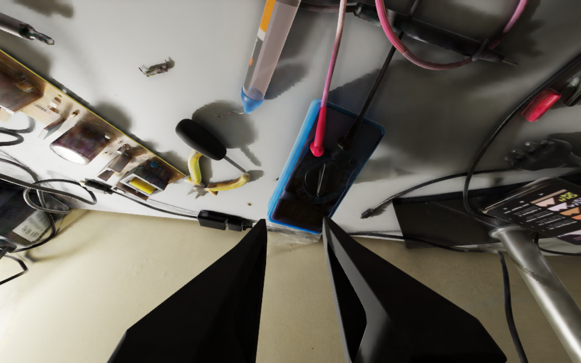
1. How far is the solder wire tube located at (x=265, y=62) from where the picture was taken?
131 mm
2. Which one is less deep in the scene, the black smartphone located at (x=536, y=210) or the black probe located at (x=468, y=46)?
the black probe
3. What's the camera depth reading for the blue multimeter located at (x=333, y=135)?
156 mm
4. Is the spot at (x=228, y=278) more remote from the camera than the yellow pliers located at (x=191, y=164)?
no
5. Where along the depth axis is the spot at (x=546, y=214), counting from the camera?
224 mm
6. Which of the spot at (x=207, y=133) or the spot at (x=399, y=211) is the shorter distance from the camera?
the spot at (x=207, y=133)
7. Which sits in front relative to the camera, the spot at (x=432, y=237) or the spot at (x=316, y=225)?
the spot at (x=316, y=225)
